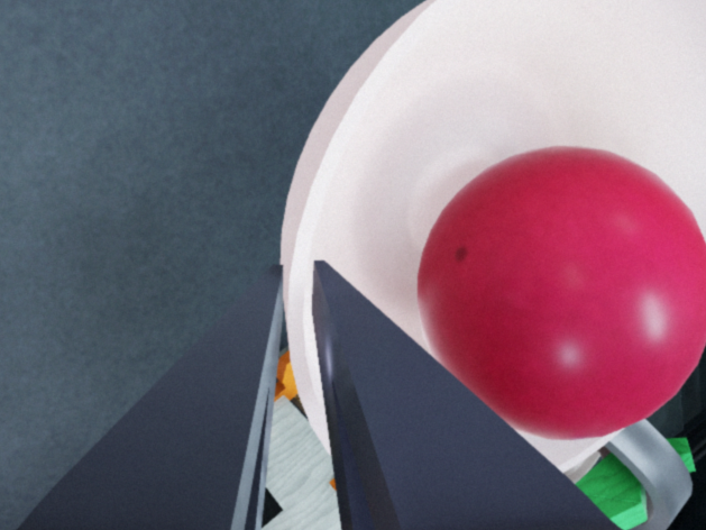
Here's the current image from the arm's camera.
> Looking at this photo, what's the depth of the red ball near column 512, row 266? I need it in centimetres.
about 11.8 centimetres
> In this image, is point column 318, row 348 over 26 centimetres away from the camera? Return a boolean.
false
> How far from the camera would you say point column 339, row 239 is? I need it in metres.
about 0.139 metres
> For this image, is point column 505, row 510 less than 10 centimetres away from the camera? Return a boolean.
true
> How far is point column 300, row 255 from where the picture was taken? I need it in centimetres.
about 10.3 centimetres
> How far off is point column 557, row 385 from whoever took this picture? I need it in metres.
about 0.119 metres
